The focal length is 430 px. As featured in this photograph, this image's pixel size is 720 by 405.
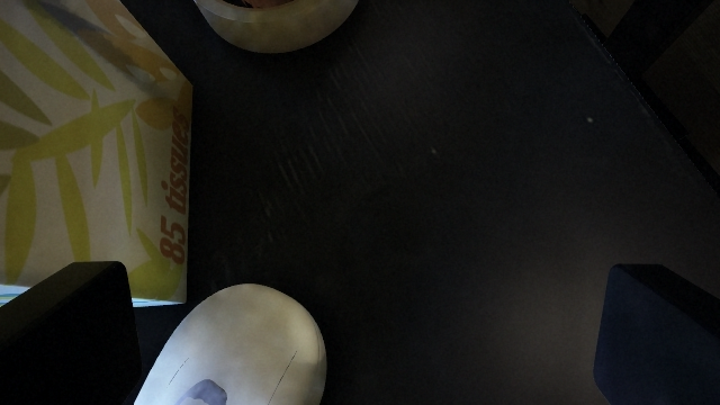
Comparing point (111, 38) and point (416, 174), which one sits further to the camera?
point (416, 174)

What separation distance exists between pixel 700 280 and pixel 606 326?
15.3cm

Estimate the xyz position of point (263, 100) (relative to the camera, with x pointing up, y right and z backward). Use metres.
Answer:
(0.052, -0.049, -0.221)

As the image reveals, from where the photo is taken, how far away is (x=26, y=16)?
119 millimetres

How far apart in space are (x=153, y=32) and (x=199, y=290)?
0.482ft

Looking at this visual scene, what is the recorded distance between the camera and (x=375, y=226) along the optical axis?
197 millimetres

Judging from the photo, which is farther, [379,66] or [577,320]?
[379,66]

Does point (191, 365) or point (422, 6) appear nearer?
point (191, 365)

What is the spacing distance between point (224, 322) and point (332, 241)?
5.9cm

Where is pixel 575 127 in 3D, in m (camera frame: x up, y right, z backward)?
(0.035, 0.100, -0.201)

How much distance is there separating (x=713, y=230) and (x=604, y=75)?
8.3cm

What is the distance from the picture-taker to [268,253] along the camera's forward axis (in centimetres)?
19.9

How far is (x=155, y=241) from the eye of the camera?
174 mm

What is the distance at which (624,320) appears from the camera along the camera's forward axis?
62 millimetres

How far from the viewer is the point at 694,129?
3.059ft

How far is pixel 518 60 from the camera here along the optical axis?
0.213 metres

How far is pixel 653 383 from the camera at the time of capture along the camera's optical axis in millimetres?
56

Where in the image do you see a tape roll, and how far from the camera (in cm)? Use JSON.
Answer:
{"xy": [224, 19], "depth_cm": 20.7}
